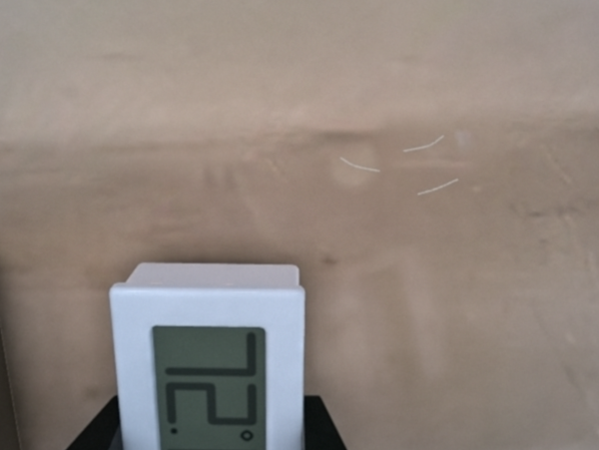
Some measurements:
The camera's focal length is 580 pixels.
distance camera to the point at x=247, y=414:
4.1 inches.
camera range to the point at x=278, y=294:
3.8 inches.
true distance the point at x=170, y=443 to the point at x=272, y=352:
1.1 inches.
